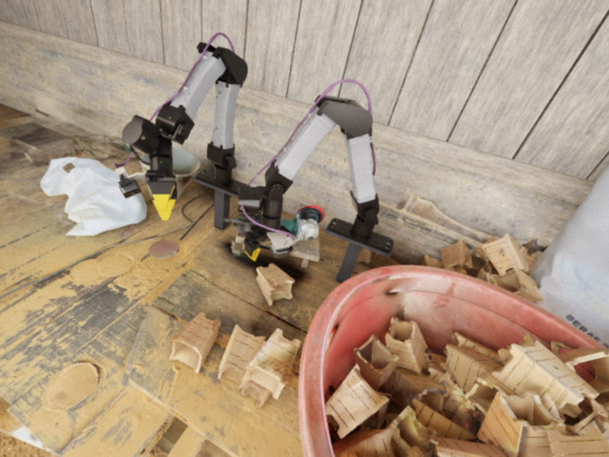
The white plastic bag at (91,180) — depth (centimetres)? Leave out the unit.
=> 96.2
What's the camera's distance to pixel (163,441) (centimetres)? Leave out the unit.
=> 62.2
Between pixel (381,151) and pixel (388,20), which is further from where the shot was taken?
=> pixel (381,151)
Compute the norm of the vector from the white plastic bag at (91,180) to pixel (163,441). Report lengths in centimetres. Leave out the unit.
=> 84.2
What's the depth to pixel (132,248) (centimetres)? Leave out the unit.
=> 96.4
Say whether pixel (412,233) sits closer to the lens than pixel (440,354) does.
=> no
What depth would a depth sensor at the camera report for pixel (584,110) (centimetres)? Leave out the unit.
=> 87.3
